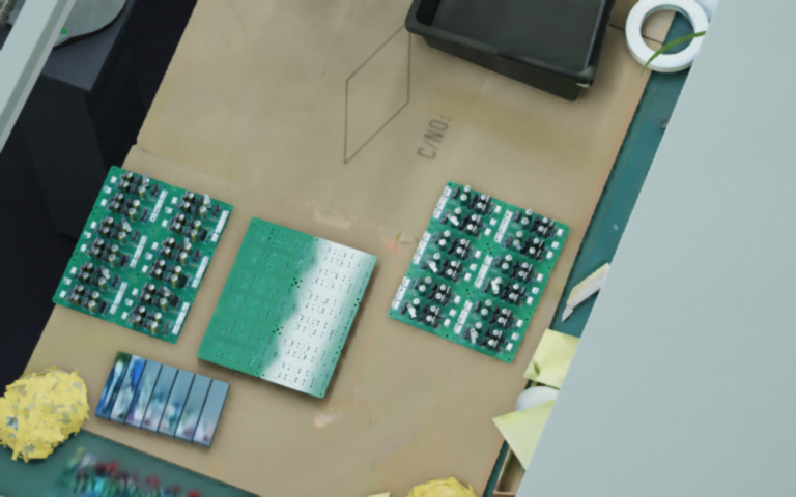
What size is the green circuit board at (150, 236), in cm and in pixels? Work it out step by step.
Real span ≈ 20.5 cm
Endpoints: (114, 321), (172, 185)
Span in pixels = sqrt((172 - 114)^2 + (321 - 185)^2) = 148 px
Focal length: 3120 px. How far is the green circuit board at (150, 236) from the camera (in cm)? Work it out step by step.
Depth = focal length * real span / span in pixels = 3120 * 20.5 / 148 = 432.2 cm
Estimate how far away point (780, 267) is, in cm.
309.0
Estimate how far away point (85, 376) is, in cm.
405.4
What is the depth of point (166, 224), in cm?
412.6
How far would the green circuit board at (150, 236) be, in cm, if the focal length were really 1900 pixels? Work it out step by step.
Depth = focal length * real span / span in pixels = 1900 * 20.5 / 148 = 263.2 cm
